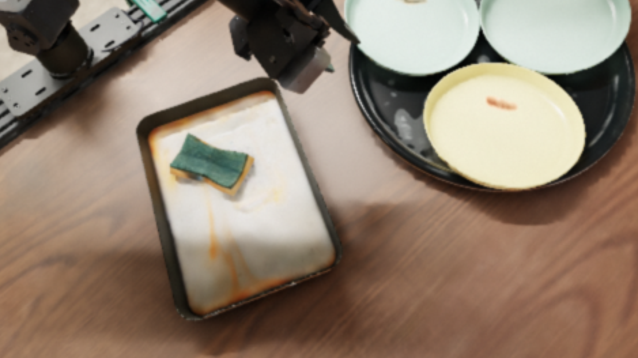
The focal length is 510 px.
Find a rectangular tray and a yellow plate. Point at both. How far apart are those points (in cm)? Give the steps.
Rectangular tray: at (276, 232), depth ≈ 59.1 cm
Yellow plate: at (523, 135), depth ≈ 62.0 cm
Offset across the image ≈ 31.7 cm
Depth offset = 62.0 - 59.1 = 2.9 cm
Straight-line distance = sqrt(offset across the image^2 + depth offset^2) = sqrt(31.7^2 + 2.9^2) = 31.8 cm
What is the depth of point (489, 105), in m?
0.649
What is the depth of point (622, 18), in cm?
66.6
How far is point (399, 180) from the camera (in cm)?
62.5
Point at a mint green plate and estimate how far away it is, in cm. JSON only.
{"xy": [407, 34], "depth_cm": 70.1}
